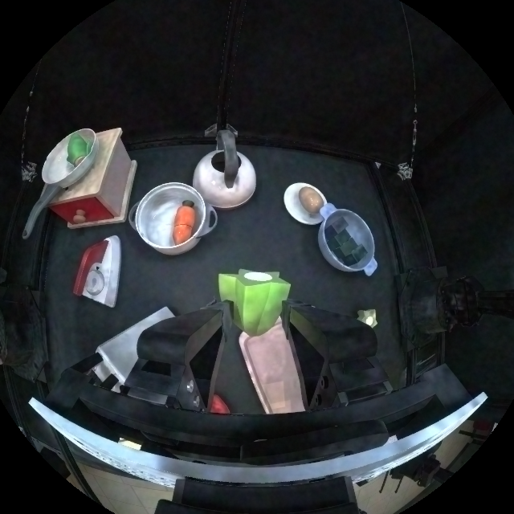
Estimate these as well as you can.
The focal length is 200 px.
<question>Tell me the end-effector-frame translation to the white frying pan at x=66, y=173.</question>
<answer>Left: 31.9 centimetres, up: 13.6 centimetres and forward: 13.4 centimetres</answer>
<question>Are my finger tips less than 20 centimetres off from the white toy iron at x=102, y=263? Reply YES or NO.</question>
<answer>NO</answer>
<question>pointing at the white pot at x=161, y=209: required horizontal and vertical move</question>
<answer>Left: 17.6 centimetres and up: 4.4 centimetres</answer>
